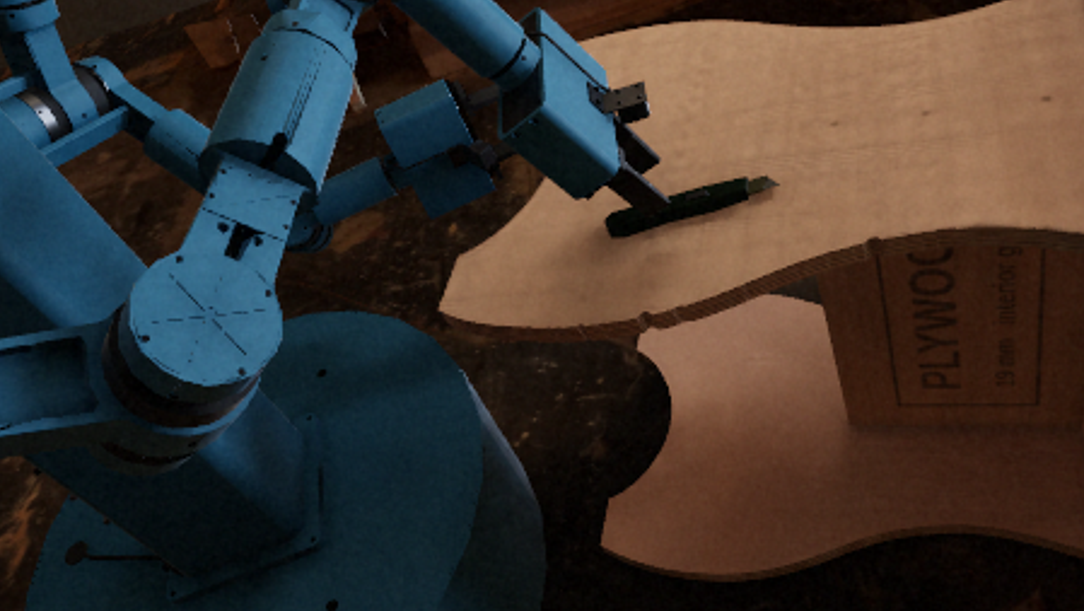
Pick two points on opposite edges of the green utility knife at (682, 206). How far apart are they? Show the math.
Real size ≈ 14.8 cm
Edges: (606, 228), (772, 181)
Size in pixels = √((772 - 606)² + (228 - 181)²) = 173 px
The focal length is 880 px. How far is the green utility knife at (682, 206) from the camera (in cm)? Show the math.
Depth = focal length · real size / size in pixels = 880 · 14.8 / 173 = 75.3 cm
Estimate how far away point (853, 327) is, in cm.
97.0
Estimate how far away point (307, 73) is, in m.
0.516
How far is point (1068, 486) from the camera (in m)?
0.974
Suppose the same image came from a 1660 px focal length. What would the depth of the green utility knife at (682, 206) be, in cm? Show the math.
Depth = focal length · real size / size in pixels = 1660 · 14.8 / 173 = 142.0 cm
